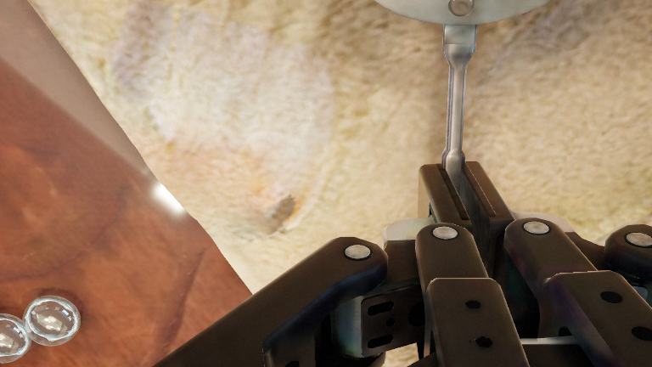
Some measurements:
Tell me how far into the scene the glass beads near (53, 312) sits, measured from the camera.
Looks like 21.2 cm.
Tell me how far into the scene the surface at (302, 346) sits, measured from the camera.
Looks like 10.5 cm.
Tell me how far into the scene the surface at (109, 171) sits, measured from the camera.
Looks like 19.9 cm.
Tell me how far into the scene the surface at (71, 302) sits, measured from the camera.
Looks like 22.1 cm.
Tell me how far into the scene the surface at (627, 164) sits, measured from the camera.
Looks like 19.7 cm.
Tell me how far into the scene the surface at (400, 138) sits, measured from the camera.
Looks like 19.0 cm.
